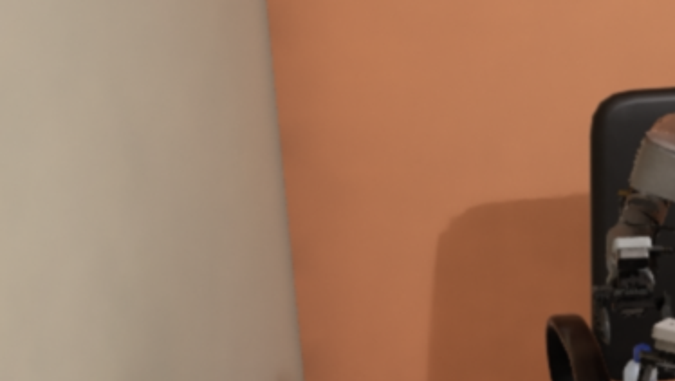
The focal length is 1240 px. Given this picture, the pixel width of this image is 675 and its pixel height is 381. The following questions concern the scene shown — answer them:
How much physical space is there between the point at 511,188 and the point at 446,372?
20.05 inches

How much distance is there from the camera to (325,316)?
10.153 ft

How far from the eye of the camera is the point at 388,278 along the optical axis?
9.996 ft

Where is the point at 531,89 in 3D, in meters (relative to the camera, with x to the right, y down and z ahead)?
(0.451, -0.236, 2.875)

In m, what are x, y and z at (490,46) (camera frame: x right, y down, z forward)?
(0.352, -0.333, 2.860)

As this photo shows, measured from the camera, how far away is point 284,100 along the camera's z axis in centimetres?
295.5

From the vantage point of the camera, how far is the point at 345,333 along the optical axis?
3.100 meters

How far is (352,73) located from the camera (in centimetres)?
291.7

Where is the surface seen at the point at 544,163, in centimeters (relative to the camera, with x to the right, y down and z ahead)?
(49.0, -6.5, 291.9)

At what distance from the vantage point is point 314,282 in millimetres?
3073

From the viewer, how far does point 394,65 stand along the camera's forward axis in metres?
2.900

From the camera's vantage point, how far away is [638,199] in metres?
1.746

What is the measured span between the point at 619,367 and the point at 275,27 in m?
1.146

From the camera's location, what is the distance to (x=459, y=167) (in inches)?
116.02

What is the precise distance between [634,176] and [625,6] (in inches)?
50.67
